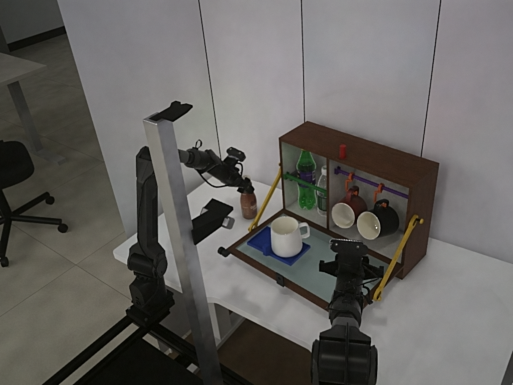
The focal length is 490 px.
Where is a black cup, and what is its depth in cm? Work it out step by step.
Pixel: (380, 217)
Edges: (360, 234), (395, 211)
Span in pixels = sqrt((395 - 360)^2 + (234 - 211)^2) = 42 px
Physical span ≈ 12.0 cm
Distance = focal length * physical span / span in pixels = 490 * 12.0 / 42 = 140.0 cm
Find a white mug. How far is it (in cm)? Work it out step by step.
Pixel: (291, 244)
Edges: (289, 216), (291, 256)
Span in pixels = sqrt((291 - 289)^2 + (256 - 216)^2) = 40 px
Physical span ≈ 11.9 cm
Distance = focal length * physical span / span in pixels = 490 * 11.9 / 40 = 145.8 cm
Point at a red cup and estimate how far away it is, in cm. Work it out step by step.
Pixel: (346, 215)
Edges: (336, 224), (361, 197)
Span in pixels = sqrt((361 - 336)^2 + (224 - 197)^2) = 37 px
Physical span ≈ 11.3 cm
Distance = focal length * physical span / span in pixels = 490 * 11.3 / 37 = 149.6 cm
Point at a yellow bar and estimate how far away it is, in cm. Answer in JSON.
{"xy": [271, 189], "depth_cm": 161.6}
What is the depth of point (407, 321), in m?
1.328
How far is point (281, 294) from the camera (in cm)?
144.7
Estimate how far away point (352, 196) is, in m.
1.501
